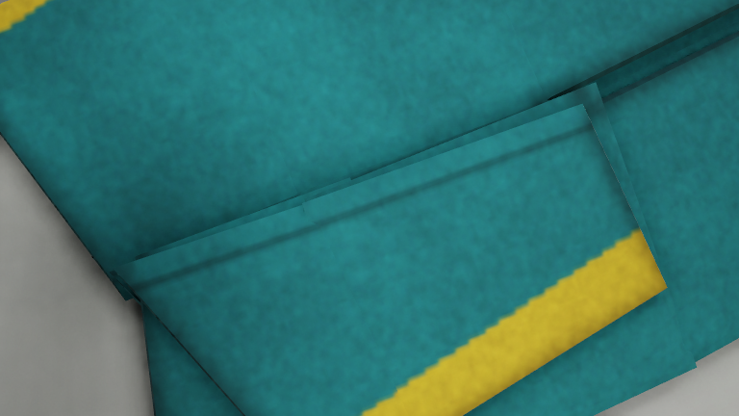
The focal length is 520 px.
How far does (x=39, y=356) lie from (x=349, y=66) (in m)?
0.113

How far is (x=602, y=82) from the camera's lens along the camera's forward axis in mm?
147

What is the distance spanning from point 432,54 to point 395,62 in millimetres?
10

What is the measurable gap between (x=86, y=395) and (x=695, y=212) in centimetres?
17.2

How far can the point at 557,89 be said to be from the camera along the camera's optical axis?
14.2 cm

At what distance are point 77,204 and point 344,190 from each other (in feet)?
0.223

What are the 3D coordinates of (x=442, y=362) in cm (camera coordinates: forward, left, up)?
(12.9, -1.8, -3.8)

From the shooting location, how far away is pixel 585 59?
142mm

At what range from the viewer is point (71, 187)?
0.132 m

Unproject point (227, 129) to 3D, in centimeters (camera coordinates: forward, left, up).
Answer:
(13.5, 3.7, 2.0)

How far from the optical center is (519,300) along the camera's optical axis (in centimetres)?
13.1

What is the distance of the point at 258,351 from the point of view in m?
0.125

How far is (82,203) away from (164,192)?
20 millimetres

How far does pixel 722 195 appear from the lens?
144 millimetres

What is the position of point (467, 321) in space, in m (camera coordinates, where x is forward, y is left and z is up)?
(0.129, -0.024, -0.028)

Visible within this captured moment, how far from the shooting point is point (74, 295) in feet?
0.461

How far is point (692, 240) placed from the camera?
14.3cm

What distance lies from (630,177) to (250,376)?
0.111m
